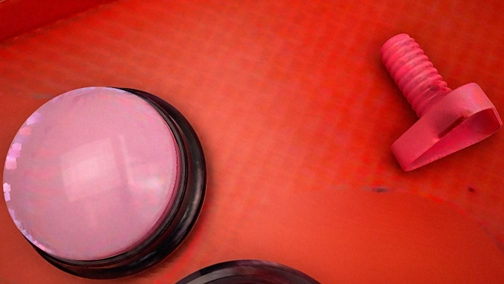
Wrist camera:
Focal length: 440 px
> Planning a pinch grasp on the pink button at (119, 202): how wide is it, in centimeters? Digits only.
8.2
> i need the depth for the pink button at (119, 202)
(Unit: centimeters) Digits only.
16.7
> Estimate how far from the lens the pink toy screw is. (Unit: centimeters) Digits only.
19.2
